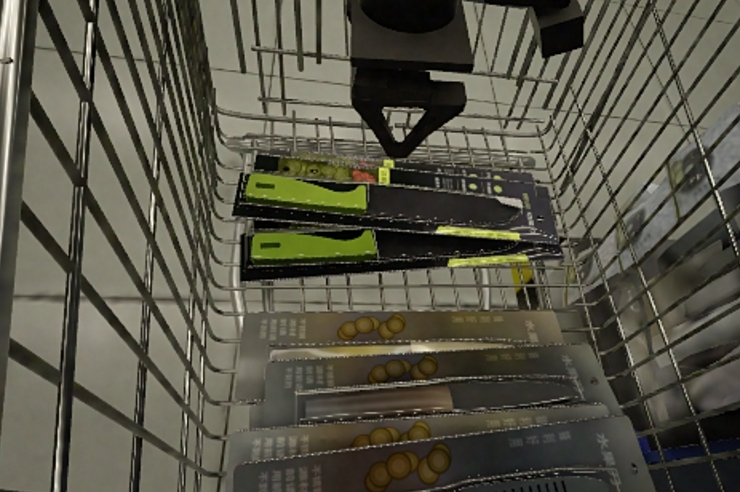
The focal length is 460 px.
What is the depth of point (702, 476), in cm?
58.8
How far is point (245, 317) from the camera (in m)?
0.392
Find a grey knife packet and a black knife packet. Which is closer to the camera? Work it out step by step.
Grey knife packet: at (390, 392), depth ≈ 35.4 cm
Black knife packet: at (443, 194), depth ≈ 48.6 cm
Comparison: 35.4 < 48.6
Answer: grey knife packet
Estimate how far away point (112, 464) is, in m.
0.694
